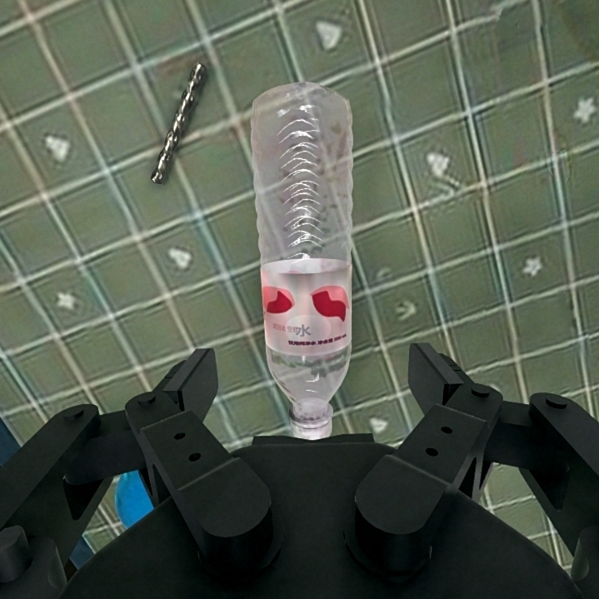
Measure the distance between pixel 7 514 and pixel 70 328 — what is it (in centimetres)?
23.9

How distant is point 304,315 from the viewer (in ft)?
0.64

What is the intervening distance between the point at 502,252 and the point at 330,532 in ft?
0.80

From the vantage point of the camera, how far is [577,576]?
0.06 metres

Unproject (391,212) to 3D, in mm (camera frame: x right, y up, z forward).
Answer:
(67, 62, 235)

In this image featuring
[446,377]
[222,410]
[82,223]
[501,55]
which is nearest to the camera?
[446,377]

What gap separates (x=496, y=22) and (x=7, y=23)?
12.10 inches

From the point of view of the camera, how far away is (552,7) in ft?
0.66

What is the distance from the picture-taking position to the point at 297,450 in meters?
0.08

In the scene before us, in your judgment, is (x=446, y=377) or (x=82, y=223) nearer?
(x=446, y=377)

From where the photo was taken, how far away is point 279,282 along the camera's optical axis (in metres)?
0.19

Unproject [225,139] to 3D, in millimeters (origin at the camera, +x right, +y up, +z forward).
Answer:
(-50, 109, 226)

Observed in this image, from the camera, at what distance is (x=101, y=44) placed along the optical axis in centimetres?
21.4

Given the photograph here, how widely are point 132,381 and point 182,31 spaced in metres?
0.26

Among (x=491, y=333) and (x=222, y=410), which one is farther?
(x=222, y=410)

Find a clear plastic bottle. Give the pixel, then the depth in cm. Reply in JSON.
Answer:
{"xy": [313, 318], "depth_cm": 19.4}

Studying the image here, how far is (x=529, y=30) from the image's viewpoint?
0.20m

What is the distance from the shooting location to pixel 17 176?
0.777ft
